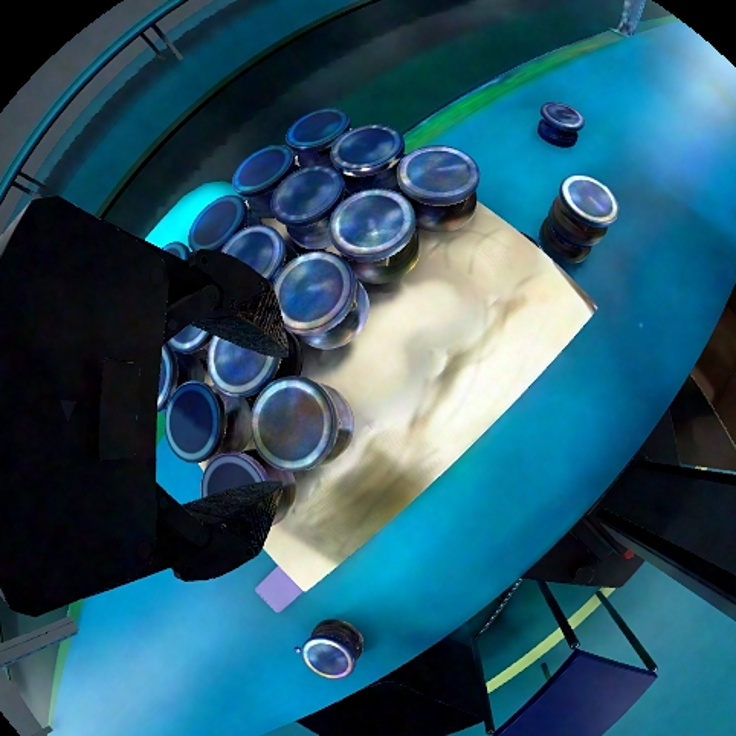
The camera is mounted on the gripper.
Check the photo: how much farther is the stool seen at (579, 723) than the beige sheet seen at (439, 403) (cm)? Around 8.4 cm
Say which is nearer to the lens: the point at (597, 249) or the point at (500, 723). The point at (597, 249)
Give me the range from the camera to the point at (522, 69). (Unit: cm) Around 38.6 cm
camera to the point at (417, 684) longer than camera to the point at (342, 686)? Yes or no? Yes
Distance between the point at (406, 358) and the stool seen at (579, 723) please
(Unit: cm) Around 86.7 cm
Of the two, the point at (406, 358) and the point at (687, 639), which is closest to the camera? The point at (406, 358)
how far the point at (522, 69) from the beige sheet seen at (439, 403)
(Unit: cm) Around 61.7 cm
